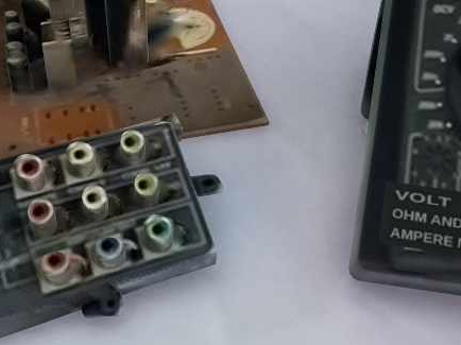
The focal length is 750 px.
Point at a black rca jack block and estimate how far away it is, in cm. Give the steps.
Location: (55, 231)
Edges: (64, 142), (104, 317)
Span in the image = sqrt((104 - 64)**2 + (317 - 142)**2) = 180 px
True span ~ 5.9 cm
Depth = focal length * true span / span in the image = 750 * 5.9 / 180 = 24.6 cm
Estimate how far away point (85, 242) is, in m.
0.224
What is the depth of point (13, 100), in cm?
30.2
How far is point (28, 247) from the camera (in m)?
0.223
